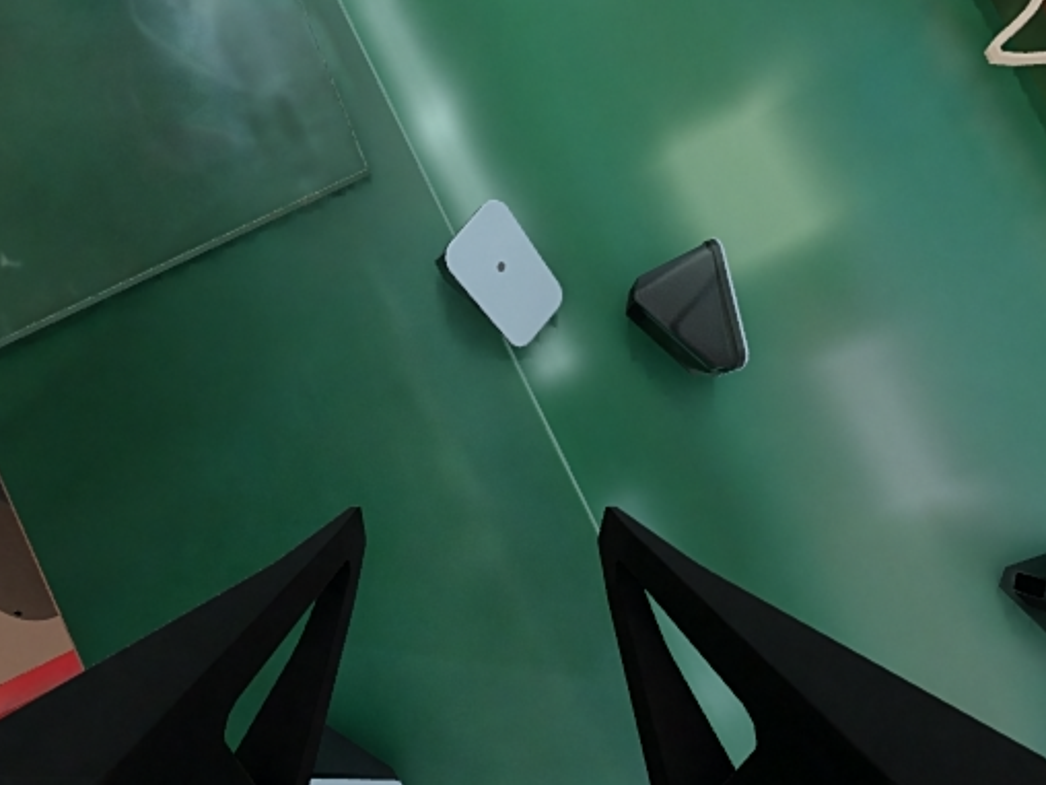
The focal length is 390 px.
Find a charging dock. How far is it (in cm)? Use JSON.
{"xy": [489, 270], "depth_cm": 20.6}
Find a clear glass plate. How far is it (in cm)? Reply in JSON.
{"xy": [29, 124], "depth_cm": 23.8}
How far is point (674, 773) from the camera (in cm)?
7.7
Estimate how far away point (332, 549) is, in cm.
9.0
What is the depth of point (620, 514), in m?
0.102
